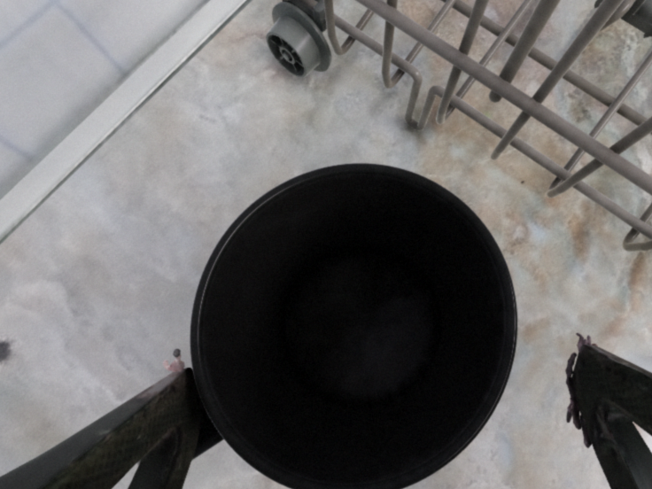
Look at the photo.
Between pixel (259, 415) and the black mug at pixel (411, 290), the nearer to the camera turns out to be pixel (259, 415).
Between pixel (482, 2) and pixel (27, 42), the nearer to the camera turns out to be pixel (482, 2).
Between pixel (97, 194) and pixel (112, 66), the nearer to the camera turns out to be pixel (97, 194).
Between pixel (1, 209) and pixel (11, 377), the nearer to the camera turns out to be pixel (11, 377).
